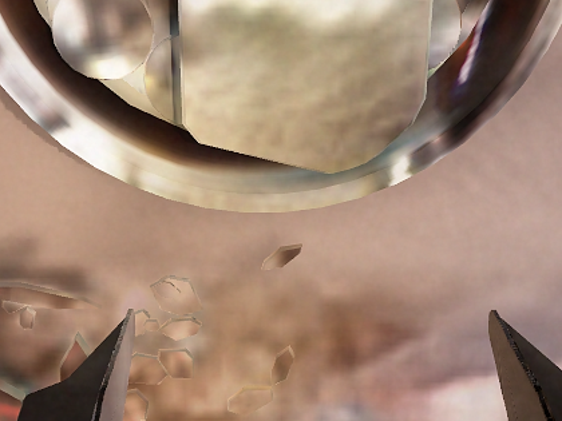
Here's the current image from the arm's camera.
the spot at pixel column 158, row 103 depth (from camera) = 25.4 centimeters.
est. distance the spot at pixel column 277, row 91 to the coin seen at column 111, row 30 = 4.3 centimeters.
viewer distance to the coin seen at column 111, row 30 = 24.3 centimeters.
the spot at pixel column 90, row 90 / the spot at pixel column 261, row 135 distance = 4.5 centimeters.
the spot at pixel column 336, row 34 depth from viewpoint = 23.8 centimeters.
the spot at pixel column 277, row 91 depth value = 24.3 centimeters.
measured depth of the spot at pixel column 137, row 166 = 24.7 centimeters.
